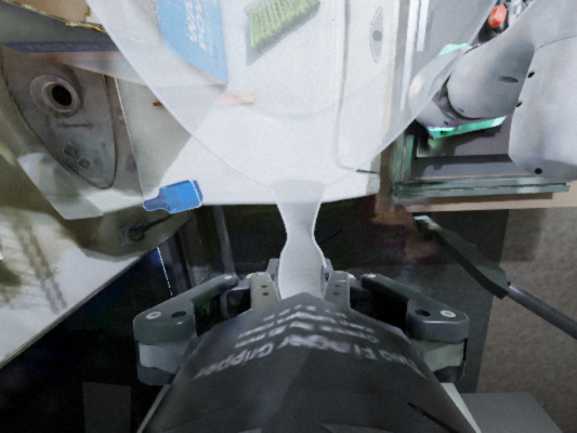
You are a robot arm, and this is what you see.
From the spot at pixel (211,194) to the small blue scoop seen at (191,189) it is 47 mm.
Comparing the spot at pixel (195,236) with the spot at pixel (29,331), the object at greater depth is the spot at pixel (195,236).
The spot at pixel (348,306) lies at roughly 102 mm from the camera.
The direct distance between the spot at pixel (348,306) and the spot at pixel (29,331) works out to 921 mm.
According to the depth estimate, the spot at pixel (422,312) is 104 mm from the camera.
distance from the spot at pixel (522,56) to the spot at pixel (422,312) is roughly 388 mm
